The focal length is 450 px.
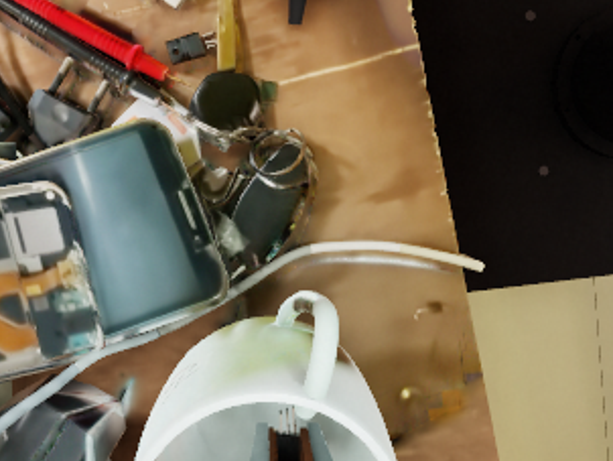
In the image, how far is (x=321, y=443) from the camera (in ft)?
0.542

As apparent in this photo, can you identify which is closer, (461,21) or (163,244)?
(163,244)

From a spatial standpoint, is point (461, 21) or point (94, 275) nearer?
point (94, 275)

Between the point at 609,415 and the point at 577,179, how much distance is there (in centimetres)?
72.4

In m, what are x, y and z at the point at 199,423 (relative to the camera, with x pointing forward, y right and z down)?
(0.215, -0.052, 0.091)

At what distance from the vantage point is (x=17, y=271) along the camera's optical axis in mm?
173

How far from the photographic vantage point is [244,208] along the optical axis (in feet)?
0.653

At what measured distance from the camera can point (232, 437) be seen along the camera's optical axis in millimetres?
218

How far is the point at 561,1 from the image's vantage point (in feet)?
1.937

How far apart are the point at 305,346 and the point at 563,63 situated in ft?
1.902

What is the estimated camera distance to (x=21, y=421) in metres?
0.185

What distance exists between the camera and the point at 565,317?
1044 millimetres

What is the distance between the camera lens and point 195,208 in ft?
0.616

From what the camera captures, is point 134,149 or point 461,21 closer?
point 134,149

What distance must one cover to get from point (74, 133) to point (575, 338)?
1126mm

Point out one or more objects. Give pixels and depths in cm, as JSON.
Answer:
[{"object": "dark grey phone", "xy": [173, 269], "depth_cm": 19.1}, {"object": "white cable", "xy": [236, 289], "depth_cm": 21.1}]

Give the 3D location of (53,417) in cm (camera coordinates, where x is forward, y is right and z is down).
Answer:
(18.4, -10.7, 7.8)

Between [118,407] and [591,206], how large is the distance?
621 mm
